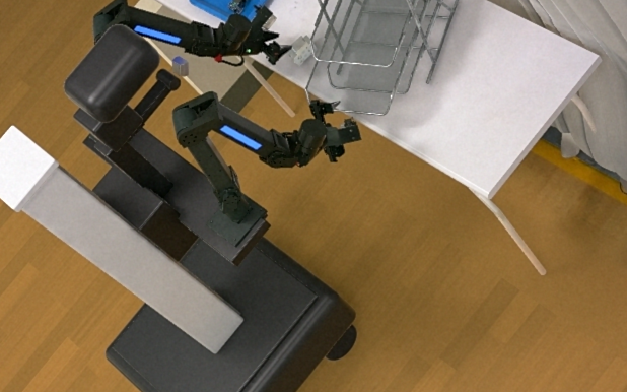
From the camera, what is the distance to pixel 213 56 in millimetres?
3716

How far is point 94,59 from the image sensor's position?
11.394 ft

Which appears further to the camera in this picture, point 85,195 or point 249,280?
point 249,280

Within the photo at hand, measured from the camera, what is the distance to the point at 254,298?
13.622ft

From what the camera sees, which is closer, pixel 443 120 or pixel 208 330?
pixel 443 120

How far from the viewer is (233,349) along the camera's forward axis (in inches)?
161.49

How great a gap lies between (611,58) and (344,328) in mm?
1138

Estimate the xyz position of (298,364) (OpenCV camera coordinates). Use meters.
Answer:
(-0.041, 0.473, 4.088)

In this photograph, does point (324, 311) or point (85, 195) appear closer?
point (85, 195)

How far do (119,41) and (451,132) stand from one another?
2.770ft

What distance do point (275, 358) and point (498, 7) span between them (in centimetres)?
115.2

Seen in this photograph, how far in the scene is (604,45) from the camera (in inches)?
136.04

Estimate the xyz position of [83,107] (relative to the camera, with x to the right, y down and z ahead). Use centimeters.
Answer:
(-54.6, -21.1, 344.6)

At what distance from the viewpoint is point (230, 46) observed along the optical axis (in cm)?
370.4

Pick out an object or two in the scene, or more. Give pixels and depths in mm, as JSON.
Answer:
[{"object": "silver mesh rack", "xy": [357, 35], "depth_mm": 3677}]

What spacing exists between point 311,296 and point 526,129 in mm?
884

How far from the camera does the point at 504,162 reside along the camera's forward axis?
11.442 ft

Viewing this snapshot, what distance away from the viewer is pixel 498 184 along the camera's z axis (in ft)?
11.417
